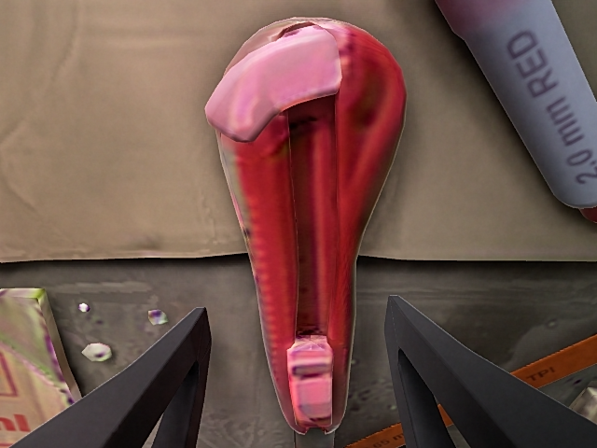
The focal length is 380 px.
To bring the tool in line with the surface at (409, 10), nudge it right.
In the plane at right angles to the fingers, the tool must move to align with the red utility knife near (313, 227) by 0.2 inches right and 1.1 inches up.
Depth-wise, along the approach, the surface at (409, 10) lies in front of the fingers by 0.4 inches.
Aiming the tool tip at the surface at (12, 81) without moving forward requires 2.6 inches left and 2.5 inches up.
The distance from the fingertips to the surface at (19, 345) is 3.9 inches.
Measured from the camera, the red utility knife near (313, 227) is 4.1 inches away.
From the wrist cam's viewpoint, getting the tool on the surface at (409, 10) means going up.
